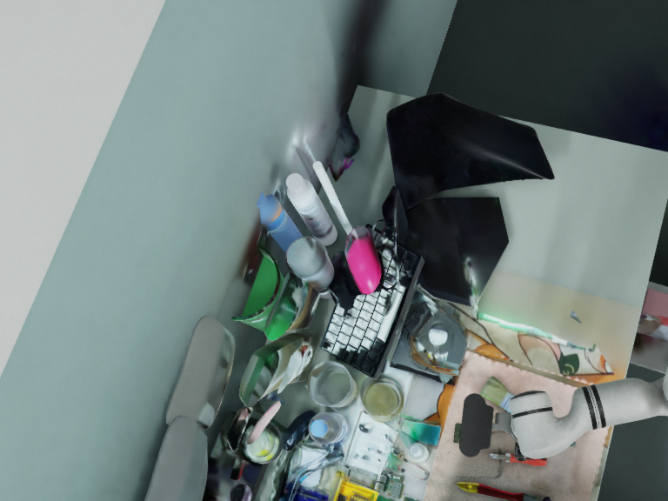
The camera is separated from the black curved shell located at x=445, y=141 by 1.53 m.
Looking through the camera, the point at x=471, y=347 is about 1.53 m away.
The distance between the lens and the point at x=472, y=323 is 1.55 m.
Seen from the camera, the white spray can located at x=317, y=223 lies at a depth of 1.52 m.
The black panel located at x=478, y=230 sits 1.58 m from the camera.
